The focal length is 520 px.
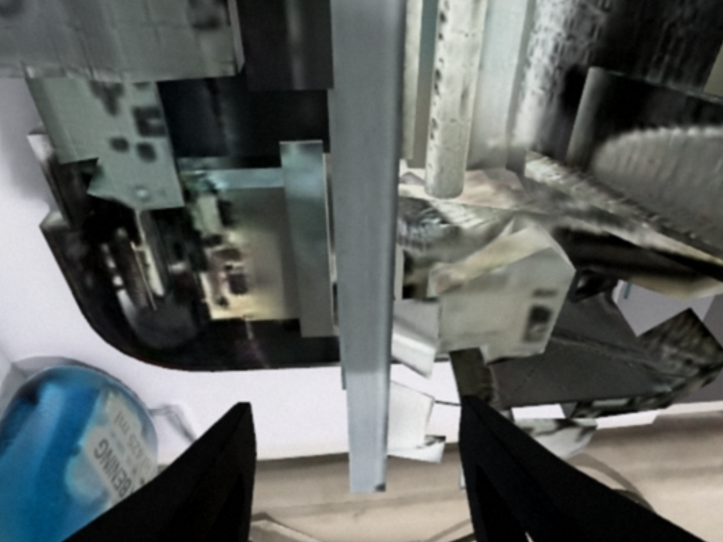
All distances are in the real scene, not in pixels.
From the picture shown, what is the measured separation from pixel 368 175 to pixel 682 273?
0.327 feet

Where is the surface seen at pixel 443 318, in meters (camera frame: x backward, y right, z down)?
(-0.166, 0.026, 0.015)

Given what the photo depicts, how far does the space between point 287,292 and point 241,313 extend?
1.02 inches

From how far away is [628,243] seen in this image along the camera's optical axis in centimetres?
15.5

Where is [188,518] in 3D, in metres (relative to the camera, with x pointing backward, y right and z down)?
(-0.070, -0.024, 0.034)

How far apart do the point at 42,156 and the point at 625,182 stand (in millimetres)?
197

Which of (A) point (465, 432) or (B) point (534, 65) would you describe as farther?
(B) point (534, 65)

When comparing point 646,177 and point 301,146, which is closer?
point 646,177

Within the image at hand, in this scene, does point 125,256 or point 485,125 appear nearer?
point 485,125

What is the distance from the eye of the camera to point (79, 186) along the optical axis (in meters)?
0.213

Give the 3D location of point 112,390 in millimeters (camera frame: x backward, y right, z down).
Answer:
(-295, -143, 69)

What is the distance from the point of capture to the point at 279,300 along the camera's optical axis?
0.243 meters

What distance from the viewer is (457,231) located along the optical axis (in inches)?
6.17

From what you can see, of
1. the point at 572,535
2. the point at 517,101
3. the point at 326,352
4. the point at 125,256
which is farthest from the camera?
the point at 326,352

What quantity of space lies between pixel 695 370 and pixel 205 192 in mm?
196

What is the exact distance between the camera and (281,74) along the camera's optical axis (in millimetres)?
114

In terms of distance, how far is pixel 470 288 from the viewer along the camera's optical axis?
159mm

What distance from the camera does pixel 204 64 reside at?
0.113 metres

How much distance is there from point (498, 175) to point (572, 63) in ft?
0.143

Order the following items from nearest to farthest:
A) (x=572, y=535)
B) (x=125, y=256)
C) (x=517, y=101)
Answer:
(x=572, y=535)
(x=517, y=101)
(x=125, y=256)

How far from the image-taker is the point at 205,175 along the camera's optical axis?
21.3 cm

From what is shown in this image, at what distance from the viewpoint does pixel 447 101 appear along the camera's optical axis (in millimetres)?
150

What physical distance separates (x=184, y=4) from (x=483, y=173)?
0.112 meters
